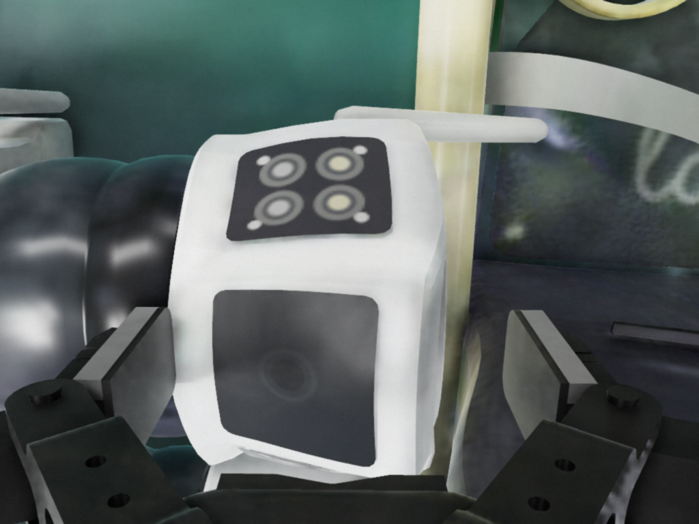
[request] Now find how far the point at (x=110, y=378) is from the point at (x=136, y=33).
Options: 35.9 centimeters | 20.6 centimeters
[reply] 20.6 centimeters
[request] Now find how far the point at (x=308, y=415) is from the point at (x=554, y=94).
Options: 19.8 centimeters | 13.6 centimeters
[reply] 19.8 centimeters
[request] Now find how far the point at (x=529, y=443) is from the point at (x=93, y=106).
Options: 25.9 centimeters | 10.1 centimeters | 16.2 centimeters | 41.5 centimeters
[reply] 25.9 centimeters
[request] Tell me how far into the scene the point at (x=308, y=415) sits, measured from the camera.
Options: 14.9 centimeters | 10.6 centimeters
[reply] 14.9 centimeters
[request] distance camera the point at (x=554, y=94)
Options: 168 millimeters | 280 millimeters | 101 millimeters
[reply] 280 millimeters
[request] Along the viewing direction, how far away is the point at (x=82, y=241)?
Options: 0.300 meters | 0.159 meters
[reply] 0.159 meters
